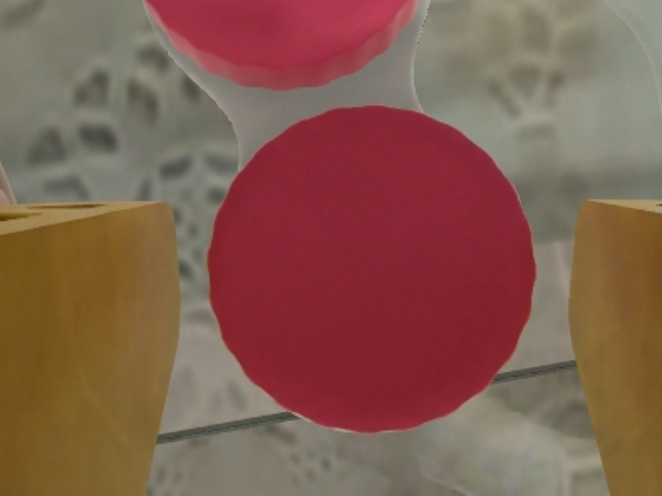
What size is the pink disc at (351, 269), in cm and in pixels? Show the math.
Real size: about 2.7 cm
Edge pixels: (209, 279), (534, 258)
Apparent size = sqrt((534 - 209)^2 + (279 - 258)^2) = 326 px
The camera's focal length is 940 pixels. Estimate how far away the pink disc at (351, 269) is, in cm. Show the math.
Depth = focal length * real size / apparent size = 940 * 2.7 / 326 = 7.8 cm
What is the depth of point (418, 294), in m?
0.078
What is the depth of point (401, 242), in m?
0.079
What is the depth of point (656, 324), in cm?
6.9
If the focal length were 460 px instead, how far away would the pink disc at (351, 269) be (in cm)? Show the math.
Depth = focal length * real size / apparent size = 460 * 2.7 / 326 = 3.8 cm
